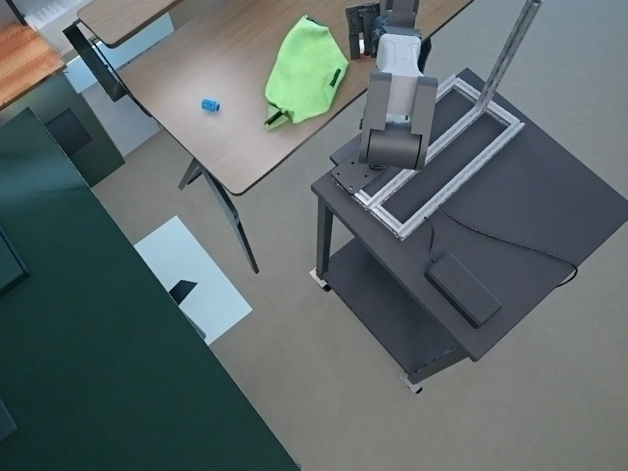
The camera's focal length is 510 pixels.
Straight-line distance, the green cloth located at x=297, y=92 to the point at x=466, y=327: 0.61 metres.
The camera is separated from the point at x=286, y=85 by 1.15 metres.
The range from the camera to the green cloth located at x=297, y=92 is 1.14 metres.
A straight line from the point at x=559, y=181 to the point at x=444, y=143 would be 0.25 metres long.
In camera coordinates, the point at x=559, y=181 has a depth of 1.07 metres.
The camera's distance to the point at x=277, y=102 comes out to 1.08 metres.
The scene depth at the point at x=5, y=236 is 1.08 metres.
